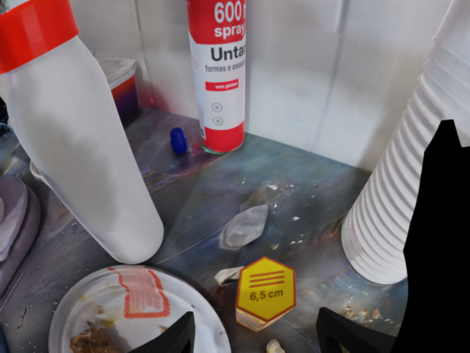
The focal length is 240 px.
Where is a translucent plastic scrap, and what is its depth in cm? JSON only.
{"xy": [241, 232], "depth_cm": 23.2}
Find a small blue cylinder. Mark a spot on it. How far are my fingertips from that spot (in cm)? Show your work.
Where the fingertips would meet: pixel (257, 321), depth ≈ 10.6 cm
Small blue cylinder: pixel (179, 146), depth ≈ 30.5 cm
Ahead = object depth - fingertip depth = 30.5 - 10.6 = 19.9 cm
Right of the fingertips ≈ -8.4 cm
Down from the fingertips ≈ -11.3 cm
Total distance = sqrt(ahead^2 + right^2 + down^2) = sqrt(19.9^2 + (-8.4)^2 + (-11.3)^2) = 24.4 cm
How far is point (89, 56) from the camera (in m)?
0.100
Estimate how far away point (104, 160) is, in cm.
12.5
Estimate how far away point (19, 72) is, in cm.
7.2
